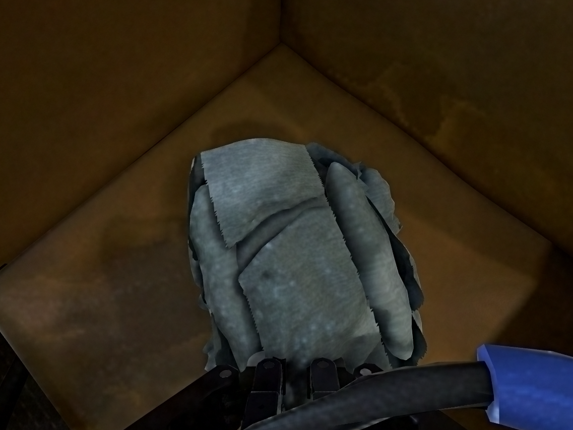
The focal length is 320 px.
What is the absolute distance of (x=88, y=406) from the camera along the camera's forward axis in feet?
1.090

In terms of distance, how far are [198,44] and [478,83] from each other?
0.942ft

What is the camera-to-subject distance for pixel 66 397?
338 millimetres

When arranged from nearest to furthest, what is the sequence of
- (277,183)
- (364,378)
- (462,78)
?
(364,378), (277,183), (462,78)

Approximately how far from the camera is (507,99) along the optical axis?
260 millimetres

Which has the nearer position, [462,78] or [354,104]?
[462,78]

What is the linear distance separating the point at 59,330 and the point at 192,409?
309 millimetres

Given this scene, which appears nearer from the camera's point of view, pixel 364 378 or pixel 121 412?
pixel 364 378

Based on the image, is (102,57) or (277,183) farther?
(102,57)

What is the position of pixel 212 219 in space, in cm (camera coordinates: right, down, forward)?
(-4.0, 0.2, 17.9)

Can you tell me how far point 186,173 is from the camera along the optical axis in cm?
40.2

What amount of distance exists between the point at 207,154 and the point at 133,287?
235 millimetres

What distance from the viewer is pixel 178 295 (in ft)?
1.149

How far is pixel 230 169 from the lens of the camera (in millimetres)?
174

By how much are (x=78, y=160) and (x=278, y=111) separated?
233 millimetres

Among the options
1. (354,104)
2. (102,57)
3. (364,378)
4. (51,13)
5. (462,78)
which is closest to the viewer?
(364,378)

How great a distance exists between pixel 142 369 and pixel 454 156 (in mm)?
402

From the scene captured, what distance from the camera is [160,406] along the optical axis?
12.5 cm

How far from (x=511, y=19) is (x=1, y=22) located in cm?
35.5

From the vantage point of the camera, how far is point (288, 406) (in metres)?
0.158

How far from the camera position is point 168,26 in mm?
324

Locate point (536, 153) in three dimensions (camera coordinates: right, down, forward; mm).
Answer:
(224, -55, 281)

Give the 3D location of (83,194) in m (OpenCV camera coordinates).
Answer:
(-0.238, -0.024, 0.392)
